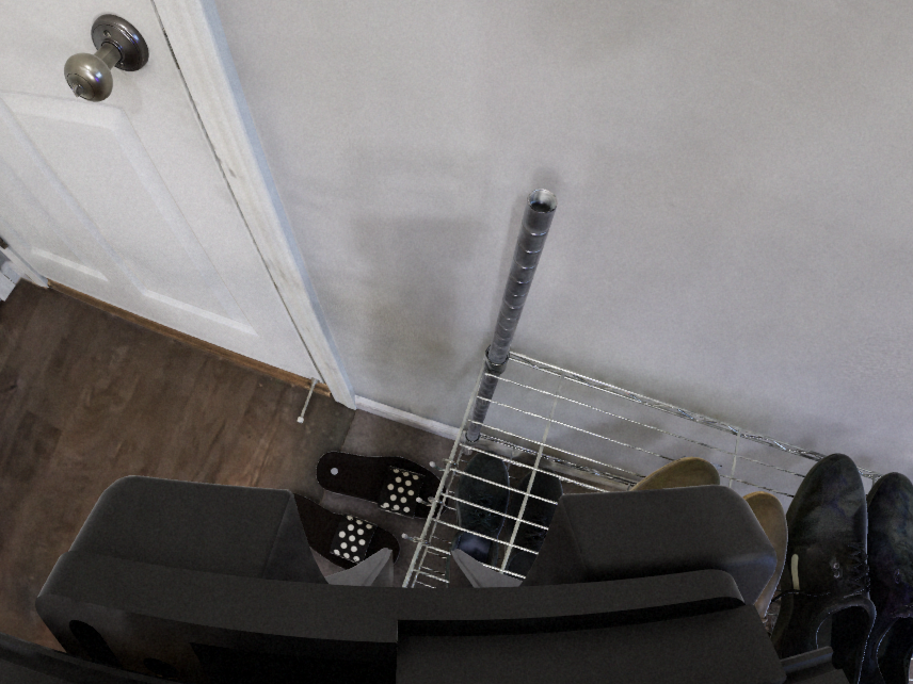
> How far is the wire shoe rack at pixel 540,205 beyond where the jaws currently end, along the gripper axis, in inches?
11.7
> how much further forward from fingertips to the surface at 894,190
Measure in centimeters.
19.1
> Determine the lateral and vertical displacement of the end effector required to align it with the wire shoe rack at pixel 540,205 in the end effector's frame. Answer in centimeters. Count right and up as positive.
(8.5, 2.3)
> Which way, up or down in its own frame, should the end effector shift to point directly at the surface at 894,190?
up
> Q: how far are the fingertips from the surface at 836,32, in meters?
0.324
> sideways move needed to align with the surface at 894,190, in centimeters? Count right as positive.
32.1
